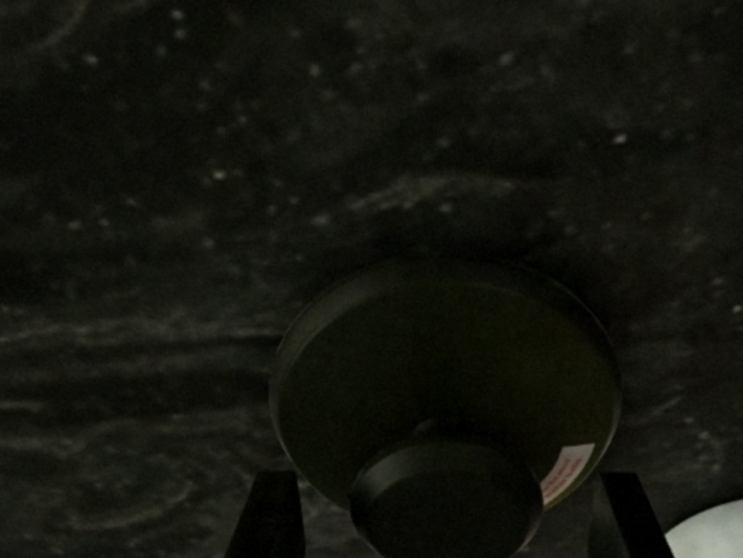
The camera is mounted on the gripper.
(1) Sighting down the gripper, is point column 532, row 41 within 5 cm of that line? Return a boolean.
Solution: False
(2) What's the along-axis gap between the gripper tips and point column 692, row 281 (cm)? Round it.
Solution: 3 cm
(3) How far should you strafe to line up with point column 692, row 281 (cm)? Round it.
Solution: 6 cm to the right
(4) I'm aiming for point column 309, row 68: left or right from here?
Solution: Left
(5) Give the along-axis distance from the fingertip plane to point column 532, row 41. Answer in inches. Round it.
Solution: 1 in
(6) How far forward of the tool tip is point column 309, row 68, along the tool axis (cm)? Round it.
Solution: 3 cm
